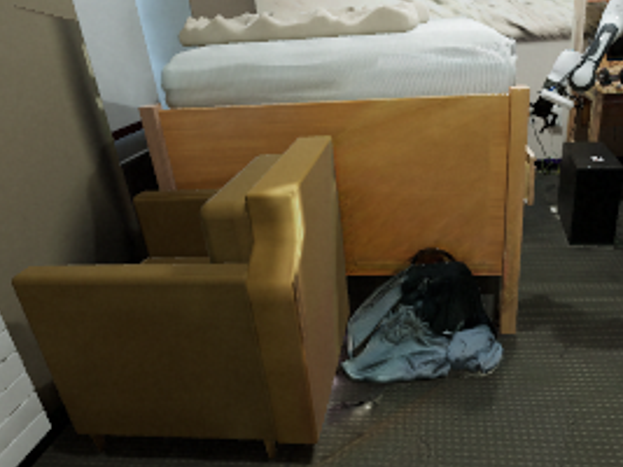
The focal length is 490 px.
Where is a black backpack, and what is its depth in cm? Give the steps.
Position in the image: (446, 290)
Opposite edges: (411, 265), (496, 338)
Size in pixels = √((496 − 411)² + (338 − 265)²) = 112 px
True size ≈ 46.0 cm
Depth = focal length × true size ÷ size in pixels = 490 × 46.0 ÷ 112 = 201.2 cm
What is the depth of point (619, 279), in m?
2.423
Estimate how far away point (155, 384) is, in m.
1.444
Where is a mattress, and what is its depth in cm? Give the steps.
Position in the image: (353, 71)
Opposite edges: (161, 70), (515, 53)
Size in pixels = √((515 − 161)² + (70 − 53)²) = 354 px
True size ≈ 133.6 cm
Depth = focal length × true size ÷ size in pixels = 490 × 133.6 ÷ 354 = 184.9 cm
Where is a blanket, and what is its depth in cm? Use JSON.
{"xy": [213, 33], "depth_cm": 201.9}
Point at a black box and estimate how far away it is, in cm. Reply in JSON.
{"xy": [582, 218], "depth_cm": 269.4}
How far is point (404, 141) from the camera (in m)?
1.813
